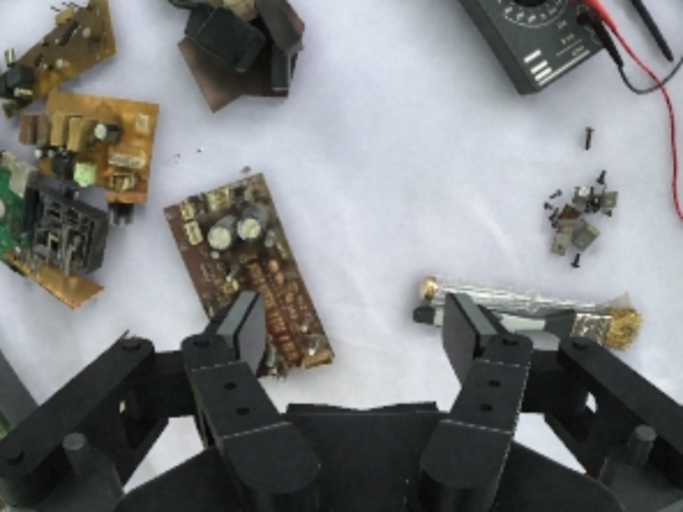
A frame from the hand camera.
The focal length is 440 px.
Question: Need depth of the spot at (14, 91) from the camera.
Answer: 24.5 cm

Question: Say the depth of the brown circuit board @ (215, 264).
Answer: 29.7 cm

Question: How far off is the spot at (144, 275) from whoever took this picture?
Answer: 30.5 cm

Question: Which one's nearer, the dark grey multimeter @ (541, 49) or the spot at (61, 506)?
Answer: the spot at (61, 506)

